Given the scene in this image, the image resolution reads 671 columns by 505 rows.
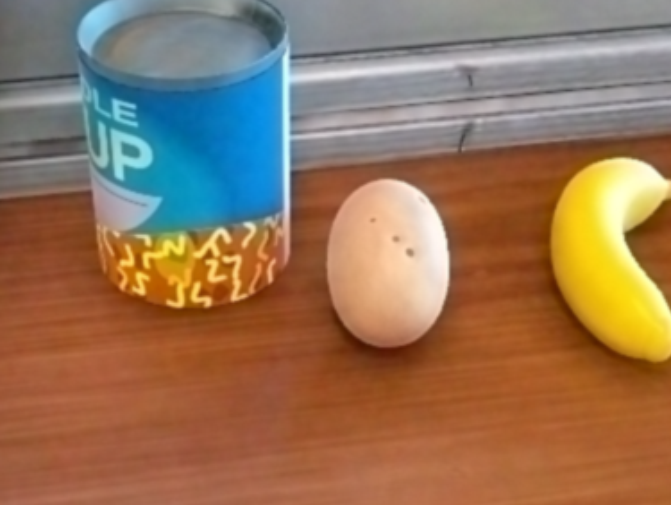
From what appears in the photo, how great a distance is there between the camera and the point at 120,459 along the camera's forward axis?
14.15 inches

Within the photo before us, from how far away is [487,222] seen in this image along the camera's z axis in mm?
457

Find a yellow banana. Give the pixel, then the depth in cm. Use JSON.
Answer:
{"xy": [636, 188], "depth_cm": 43.5}

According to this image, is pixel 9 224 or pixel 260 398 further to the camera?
pixel 9 224

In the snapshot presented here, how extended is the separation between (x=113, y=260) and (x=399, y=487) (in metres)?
0.122

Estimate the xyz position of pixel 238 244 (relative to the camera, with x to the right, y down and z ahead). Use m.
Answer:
(-0.030, -0.002, 0.404)

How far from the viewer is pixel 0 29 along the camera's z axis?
0.431 meters

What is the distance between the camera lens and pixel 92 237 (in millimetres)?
444

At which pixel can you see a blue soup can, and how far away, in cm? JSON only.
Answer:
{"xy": [219, 85], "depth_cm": 36.9}

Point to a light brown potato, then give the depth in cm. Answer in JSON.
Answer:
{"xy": [385, 239], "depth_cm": 38.2}

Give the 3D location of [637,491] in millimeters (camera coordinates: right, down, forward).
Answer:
(81, 64, 357)

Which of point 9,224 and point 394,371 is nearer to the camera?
point 394,371

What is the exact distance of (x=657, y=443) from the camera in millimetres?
372

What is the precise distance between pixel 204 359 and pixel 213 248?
0.034 meters

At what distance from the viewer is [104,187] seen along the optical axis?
1.307ft

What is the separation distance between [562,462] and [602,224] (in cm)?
8.2

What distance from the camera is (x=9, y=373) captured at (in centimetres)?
38.6

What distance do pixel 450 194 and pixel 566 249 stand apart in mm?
72

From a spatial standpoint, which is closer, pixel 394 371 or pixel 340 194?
pixel 394 371

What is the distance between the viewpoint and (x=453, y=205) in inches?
18.33
